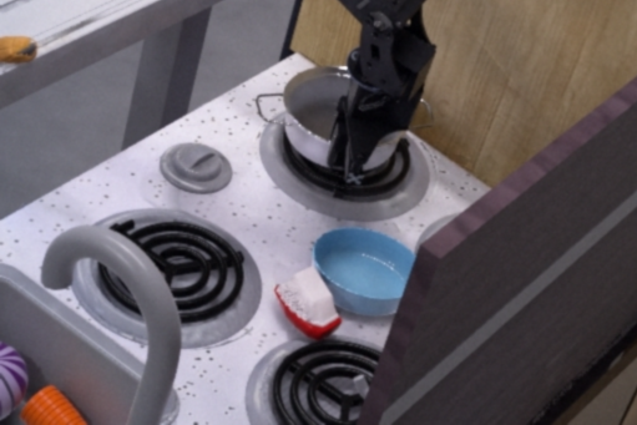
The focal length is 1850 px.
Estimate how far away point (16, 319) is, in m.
1.270
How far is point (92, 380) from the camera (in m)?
1.251
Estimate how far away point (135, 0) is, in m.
1.554
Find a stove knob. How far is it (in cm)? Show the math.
Location: (177, 168)
Endpoints: (159, 161), (233, 175)
Apparent size = sqrt((233 - 159)^2 + (175 - 161)^2) = 75 px
True size: about 5.6 cm
Distance = focal length * true size / apparent size = 1850 * 5.6 / 75 = 138.1 cm
